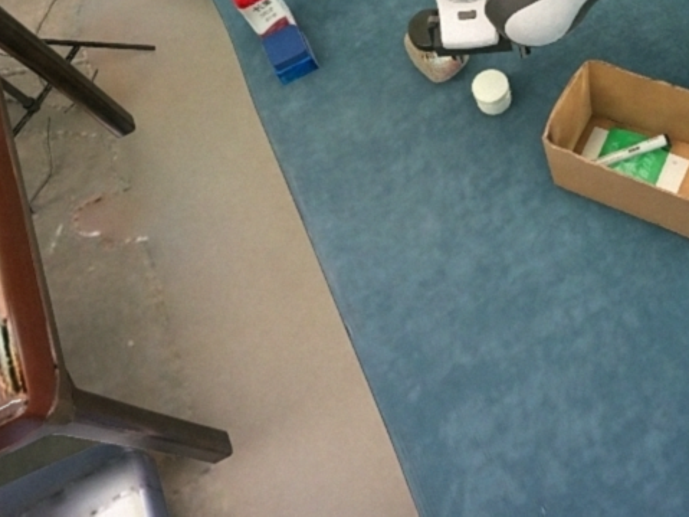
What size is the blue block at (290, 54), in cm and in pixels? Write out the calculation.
Actual size ≈ 8.4 cm
Edge pixels: (278, 30), (301, 77)
Size in the image = √((301 − 278)² + (77 − 30)²) = 52 px
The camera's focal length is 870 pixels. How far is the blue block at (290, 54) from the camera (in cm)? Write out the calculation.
Depth = focal length × actual size / size in the image = 870 × 8.4 / 52 = 140.5 cm
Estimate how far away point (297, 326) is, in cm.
205.9
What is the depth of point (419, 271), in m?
1.244
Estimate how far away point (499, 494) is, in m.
1.103
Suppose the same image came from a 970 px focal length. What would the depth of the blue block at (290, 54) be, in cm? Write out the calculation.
Depth = focal length × actual size / size in the image = 970 × 8.4 / 52 = 156.7 cm
